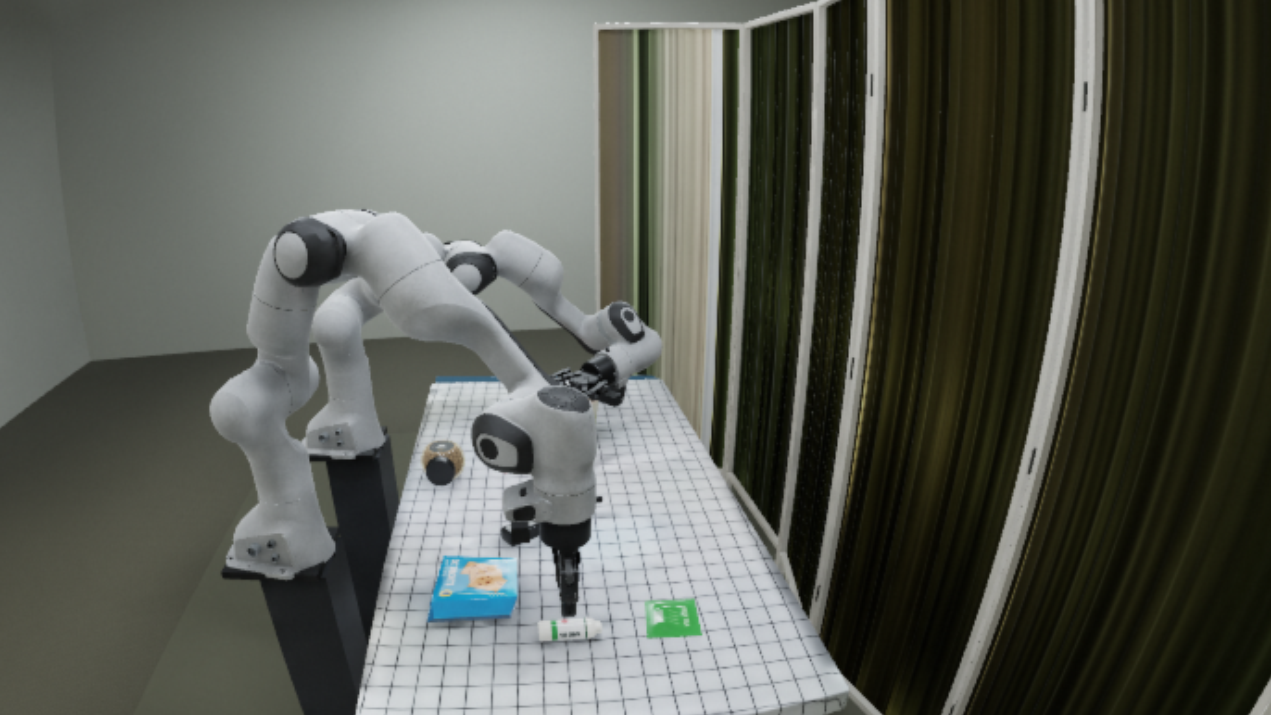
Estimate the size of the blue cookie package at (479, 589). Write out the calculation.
Physical size ~ 13.7 cm
Edge pixels: (435, 589), (516, 589)
Size in pixels = 516 - 435 = 81 px
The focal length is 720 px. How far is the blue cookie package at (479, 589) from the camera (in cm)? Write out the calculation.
Depth = focal length * physical size / size in pixels = 720 * 13.7 / 81 = 121.8 cm
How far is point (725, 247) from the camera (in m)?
2.64
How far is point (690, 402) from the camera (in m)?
2.89
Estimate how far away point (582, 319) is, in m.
1.82
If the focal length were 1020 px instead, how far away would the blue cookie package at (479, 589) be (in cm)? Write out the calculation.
Depth = focal length * physical size / size in pixels = 1020 * 13.7 / 81 = 172.5 cm
